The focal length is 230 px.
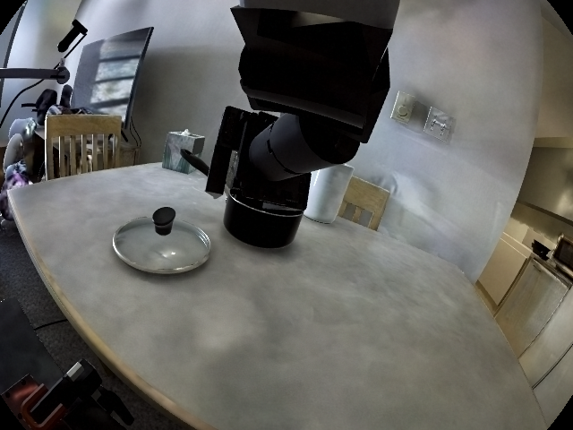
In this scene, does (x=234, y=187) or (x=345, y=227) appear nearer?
(x=234, y=187)

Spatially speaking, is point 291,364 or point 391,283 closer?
point 291,364

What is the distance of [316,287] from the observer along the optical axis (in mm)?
381

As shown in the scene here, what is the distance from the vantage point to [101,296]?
209 millimetres

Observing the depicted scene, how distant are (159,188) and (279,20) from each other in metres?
0.587

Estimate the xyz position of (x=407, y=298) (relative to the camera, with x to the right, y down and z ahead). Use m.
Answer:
(0.251, 0.173, 0.416)

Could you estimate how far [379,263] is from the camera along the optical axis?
539 millimetres

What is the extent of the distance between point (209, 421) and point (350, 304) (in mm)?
283

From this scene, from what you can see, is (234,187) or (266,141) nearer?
(266,141)

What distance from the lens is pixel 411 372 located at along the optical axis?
0.235m

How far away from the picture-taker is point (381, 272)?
0.497 meters

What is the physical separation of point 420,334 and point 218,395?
0.329m

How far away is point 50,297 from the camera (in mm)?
709

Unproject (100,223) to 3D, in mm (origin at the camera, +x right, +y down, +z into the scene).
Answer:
(-342, 16, 333)

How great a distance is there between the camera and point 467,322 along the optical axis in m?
0.371

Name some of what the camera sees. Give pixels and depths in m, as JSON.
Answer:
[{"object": "wooden chair", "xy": [68, 124], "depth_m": 0.625}, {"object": "lid", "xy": [180, 245], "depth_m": 0.327}]

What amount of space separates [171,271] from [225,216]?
0.635ft

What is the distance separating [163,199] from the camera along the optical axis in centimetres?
51.3
